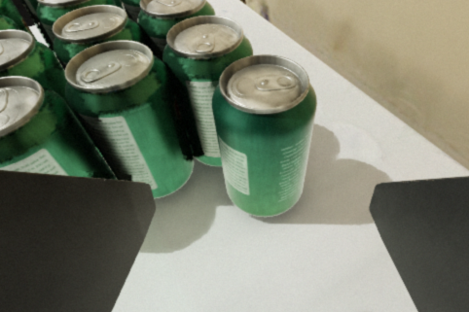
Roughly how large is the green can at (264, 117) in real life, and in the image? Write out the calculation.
Physical span ≈ 12.0 cm
Endpoints: (264, 54), (264, 216)
Apparent span = 216 − 54 = 162 px
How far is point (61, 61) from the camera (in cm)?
22.4
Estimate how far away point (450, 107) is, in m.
0.335
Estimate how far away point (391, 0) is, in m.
0.344
